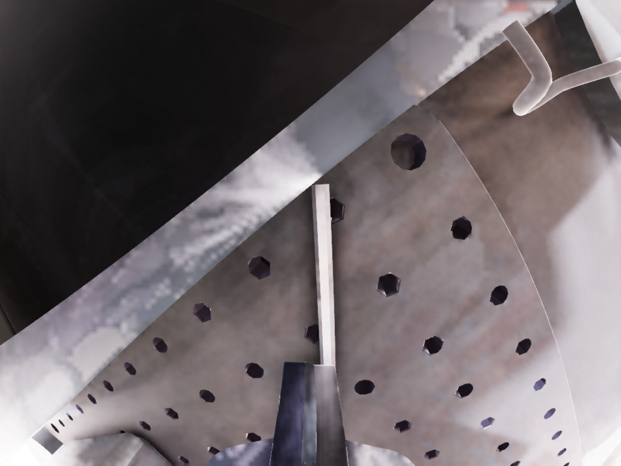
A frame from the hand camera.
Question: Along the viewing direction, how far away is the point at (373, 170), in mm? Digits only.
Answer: 72

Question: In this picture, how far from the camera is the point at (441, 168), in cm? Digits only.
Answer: 7.0

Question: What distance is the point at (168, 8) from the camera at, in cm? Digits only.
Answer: 8.0

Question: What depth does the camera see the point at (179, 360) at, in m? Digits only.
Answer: 0.089

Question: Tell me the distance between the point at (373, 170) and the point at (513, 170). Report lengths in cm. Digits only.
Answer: 5.1

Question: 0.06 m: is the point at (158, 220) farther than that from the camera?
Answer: yes

